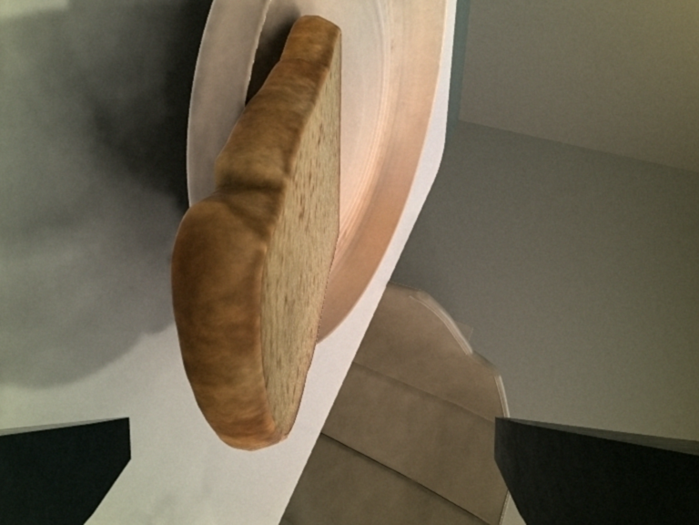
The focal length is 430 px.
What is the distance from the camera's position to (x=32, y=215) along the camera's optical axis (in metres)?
0.116

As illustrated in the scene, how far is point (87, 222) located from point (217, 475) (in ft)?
0.671

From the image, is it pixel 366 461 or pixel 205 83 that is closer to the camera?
pixel 205 83

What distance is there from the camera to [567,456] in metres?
0.070

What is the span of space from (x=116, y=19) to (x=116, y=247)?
0.069 meters

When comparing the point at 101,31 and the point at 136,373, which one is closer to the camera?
the point at 101,31

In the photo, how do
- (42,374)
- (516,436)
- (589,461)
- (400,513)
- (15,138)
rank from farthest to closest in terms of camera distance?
(400,513), (42,374), (15,138), (516,436), (589,461)

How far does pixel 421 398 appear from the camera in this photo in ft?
2.328

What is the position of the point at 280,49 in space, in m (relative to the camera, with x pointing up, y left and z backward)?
(0.084, 0.027, -0.171)

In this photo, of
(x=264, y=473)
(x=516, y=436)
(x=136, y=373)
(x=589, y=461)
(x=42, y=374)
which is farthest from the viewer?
(x=264, y=473)

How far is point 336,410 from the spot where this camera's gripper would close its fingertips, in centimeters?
64.5

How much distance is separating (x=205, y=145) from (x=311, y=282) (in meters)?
0.062

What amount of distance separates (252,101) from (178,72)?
4.5cm

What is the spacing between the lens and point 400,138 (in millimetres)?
321

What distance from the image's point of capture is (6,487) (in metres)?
0.067

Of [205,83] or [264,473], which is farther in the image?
[264,473]

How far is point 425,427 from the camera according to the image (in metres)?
0.713

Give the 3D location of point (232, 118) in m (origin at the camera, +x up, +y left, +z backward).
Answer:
(0.040, 0.032, -0.119)

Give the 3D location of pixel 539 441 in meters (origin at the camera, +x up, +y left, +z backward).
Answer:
(-0.032, -0.034, -0.078)

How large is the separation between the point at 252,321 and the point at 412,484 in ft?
2.365

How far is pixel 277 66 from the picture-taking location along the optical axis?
140mm

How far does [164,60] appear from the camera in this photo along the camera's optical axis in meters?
0.139

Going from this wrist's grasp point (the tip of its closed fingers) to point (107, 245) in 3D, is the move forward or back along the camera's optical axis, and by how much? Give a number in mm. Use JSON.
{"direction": "forward", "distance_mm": 43}

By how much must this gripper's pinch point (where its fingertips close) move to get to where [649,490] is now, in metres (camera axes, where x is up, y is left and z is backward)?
(0.010, -0.046, 0.045)

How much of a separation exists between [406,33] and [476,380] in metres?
0.521

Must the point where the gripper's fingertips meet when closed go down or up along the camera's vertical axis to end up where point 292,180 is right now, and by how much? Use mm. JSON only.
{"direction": "up", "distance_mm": 60}

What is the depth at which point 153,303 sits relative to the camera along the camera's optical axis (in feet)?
0.559
